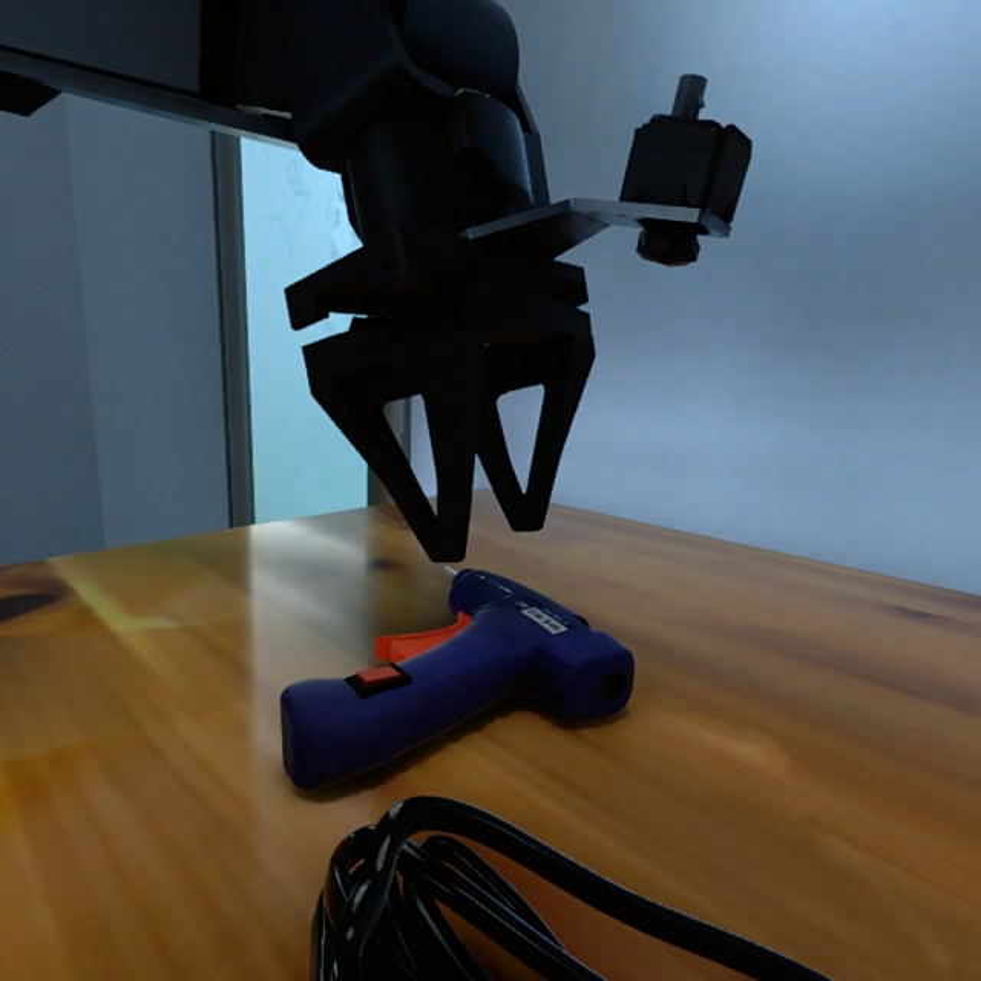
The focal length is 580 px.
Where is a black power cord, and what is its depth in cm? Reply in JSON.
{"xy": [380, 928], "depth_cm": 10.0}
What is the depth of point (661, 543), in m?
0.388
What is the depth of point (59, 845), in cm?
12.9
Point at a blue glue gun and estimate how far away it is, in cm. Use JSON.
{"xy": [505, 618], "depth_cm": 20.2}
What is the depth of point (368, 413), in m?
0.208
